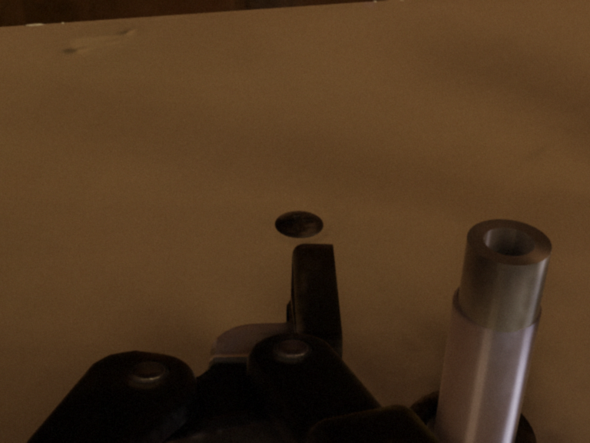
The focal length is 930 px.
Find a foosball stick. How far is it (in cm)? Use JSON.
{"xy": [508, 278], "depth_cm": 15.4}
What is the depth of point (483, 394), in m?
0.17
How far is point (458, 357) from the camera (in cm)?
16.7
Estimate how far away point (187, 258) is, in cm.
23.7
